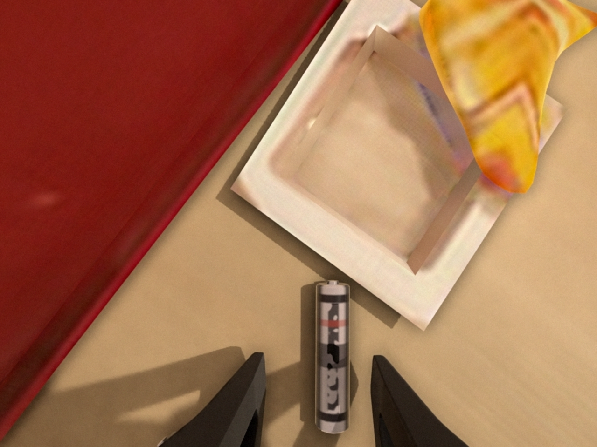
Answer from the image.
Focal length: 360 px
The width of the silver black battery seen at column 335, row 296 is 10 millimeters.
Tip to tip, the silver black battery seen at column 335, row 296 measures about 44 millimeters.
